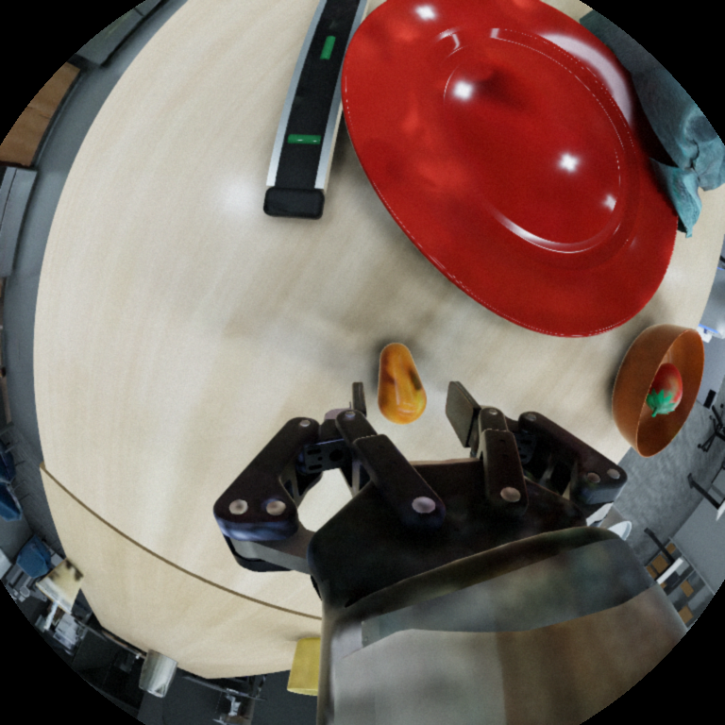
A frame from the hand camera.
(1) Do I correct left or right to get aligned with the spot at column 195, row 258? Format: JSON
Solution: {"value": "left"}
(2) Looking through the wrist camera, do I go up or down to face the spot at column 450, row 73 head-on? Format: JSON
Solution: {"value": "up"}
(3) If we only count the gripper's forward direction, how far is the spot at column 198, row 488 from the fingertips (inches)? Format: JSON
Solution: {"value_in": 0.5}
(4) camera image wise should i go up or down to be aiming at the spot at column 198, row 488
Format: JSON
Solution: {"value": "down"}
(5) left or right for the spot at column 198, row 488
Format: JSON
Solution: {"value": "left"}
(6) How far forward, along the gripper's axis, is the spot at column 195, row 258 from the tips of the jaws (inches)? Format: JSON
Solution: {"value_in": 0.6}
